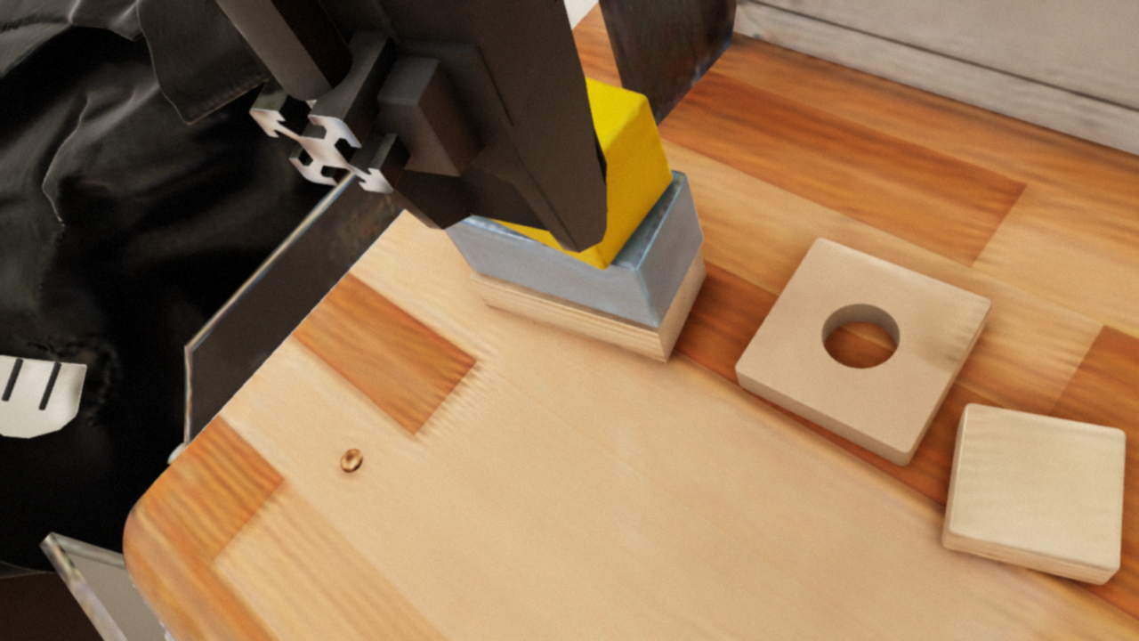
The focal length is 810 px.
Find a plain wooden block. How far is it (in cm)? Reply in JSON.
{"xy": [993, 510], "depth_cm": 16.3}
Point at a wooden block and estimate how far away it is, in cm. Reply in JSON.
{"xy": [887, 395], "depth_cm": 18.6}
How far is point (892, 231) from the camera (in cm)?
21.7
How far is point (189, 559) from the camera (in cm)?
23.0
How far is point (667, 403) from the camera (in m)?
0.211
